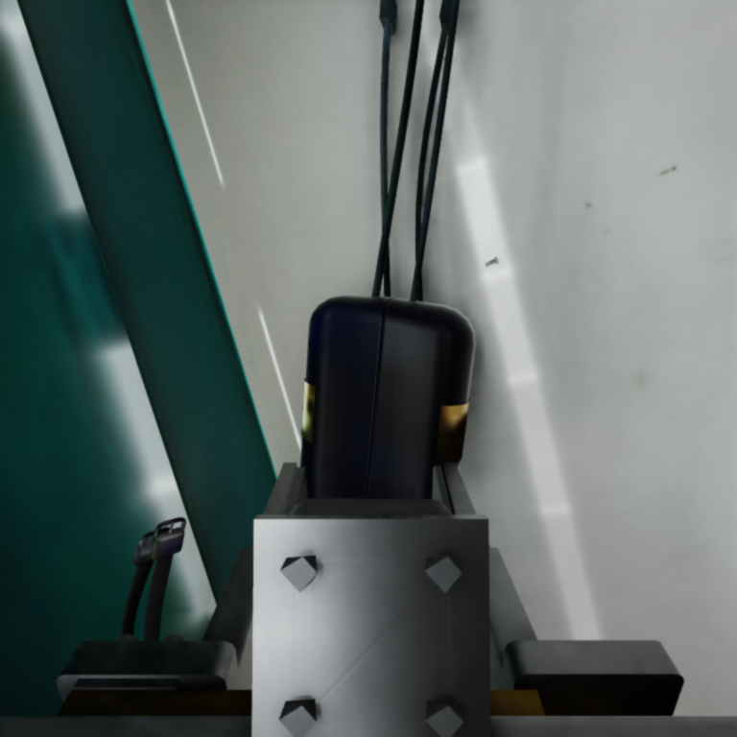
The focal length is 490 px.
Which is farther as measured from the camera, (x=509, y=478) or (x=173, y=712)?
(x=509, y=478)

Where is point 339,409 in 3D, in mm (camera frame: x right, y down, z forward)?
(-11, 15, 176)

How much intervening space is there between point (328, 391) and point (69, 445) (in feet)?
0.70

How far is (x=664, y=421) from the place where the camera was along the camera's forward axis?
20.0 centimetres

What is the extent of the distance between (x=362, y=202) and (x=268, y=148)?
0.05 metres

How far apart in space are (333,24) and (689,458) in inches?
9.24

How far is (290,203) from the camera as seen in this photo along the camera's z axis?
0.23m

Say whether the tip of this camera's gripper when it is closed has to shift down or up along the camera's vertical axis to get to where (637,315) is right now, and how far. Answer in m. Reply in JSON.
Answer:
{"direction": "up", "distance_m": 0.059}

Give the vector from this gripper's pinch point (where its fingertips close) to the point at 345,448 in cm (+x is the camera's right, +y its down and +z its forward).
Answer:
(-0.9, -0.8, 2.2)

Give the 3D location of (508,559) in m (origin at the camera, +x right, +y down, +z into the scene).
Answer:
(0.065, 0.090, 0.228)

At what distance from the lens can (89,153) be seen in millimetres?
251

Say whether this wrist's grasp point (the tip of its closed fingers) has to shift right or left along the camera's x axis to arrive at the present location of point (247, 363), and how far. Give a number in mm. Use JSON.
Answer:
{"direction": "left", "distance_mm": 62}

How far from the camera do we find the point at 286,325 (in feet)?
0.78

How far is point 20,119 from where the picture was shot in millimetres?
269

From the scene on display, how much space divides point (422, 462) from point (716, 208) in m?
0.14

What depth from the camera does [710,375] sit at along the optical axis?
0.632 feet

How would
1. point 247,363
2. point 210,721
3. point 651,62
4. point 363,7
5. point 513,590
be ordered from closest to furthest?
point 210,721 → point 513,590 → point 651,62 → point 363,7 → point 247,363

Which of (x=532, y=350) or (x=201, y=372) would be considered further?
(x=201, y=372)

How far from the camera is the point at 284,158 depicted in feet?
0.73

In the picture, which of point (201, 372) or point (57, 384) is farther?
point (57, 384)

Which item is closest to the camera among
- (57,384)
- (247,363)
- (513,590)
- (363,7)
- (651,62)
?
(513,590)

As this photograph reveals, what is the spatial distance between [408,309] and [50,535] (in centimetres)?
29.8

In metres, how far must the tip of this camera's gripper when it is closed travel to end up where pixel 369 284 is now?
0.10

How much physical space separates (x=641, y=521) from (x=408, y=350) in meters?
0.13

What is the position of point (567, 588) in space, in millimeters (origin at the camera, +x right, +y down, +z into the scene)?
(91, 101, 223)

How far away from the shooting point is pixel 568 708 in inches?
3.14

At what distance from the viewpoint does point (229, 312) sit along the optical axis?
24.4 cm
